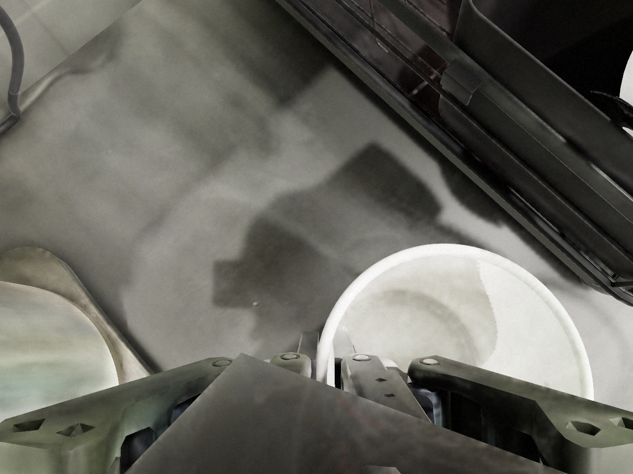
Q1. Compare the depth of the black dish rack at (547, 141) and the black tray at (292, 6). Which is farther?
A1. the black tray

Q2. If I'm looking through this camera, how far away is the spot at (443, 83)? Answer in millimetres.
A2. 201mm

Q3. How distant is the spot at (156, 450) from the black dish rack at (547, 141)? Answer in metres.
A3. 0.193m

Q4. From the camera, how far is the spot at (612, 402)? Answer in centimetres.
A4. 27.1cm

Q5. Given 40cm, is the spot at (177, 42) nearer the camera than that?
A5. yes

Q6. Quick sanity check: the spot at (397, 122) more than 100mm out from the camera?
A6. yes

